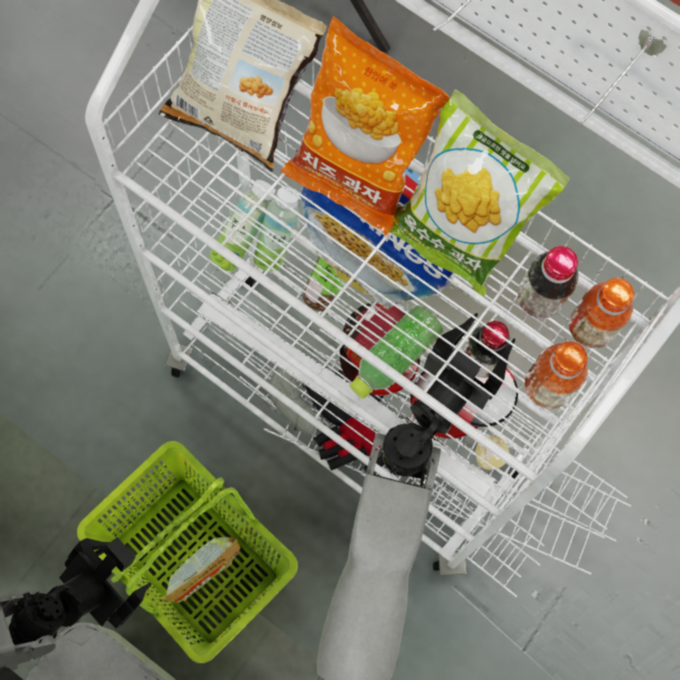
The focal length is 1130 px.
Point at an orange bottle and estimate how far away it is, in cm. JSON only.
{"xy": [599, 310], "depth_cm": 133.4}
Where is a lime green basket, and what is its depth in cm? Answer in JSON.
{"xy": [287, 565], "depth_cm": 208.1}
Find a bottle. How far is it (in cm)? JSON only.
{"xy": [551, 294], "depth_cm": 135.3}
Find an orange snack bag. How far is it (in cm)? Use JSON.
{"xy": [368, 161], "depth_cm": 139.3}
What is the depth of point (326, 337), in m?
2.376
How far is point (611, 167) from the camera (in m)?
2.511
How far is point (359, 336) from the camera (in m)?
1.847
